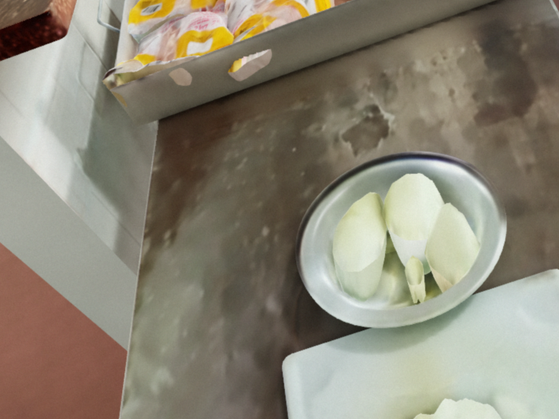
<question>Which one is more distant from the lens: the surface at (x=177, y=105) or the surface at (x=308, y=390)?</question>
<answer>the surface at (x=177, y=105)</answer>
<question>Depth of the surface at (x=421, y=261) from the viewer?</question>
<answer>68.1 centimetres</answer>
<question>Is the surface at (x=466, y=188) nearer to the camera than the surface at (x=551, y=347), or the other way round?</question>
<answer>the surface at (x=551, y=347)</answer>
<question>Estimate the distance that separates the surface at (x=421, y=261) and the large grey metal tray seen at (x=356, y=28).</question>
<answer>39.6 centimetres</answer>
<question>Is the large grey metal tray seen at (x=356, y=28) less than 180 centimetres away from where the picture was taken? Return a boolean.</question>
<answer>true</answer>
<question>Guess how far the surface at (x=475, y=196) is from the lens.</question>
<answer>69.0 centimetres</answer>
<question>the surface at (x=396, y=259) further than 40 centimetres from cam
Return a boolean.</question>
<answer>true</answer>
